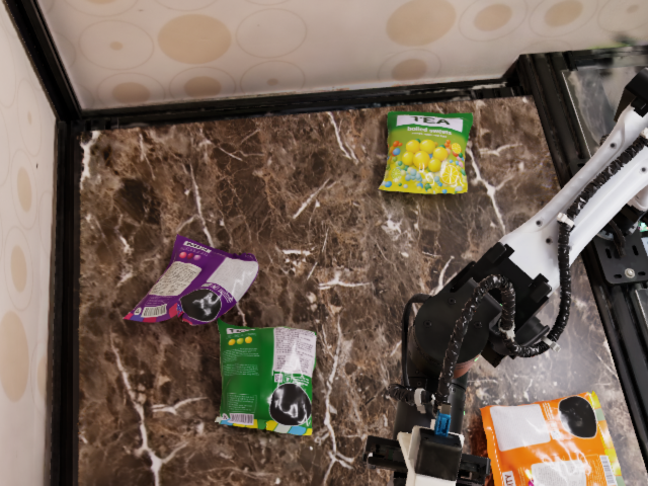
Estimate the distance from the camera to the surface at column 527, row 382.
about 98.6 cm
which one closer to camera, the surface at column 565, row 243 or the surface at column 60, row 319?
the surface at column 565, row 243
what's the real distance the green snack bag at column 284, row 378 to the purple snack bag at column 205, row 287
about 15.7 cm
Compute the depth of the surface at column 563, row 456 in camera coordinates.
about 90.9 cm
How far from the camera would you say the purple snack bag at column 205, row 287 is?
about 96.8 cm
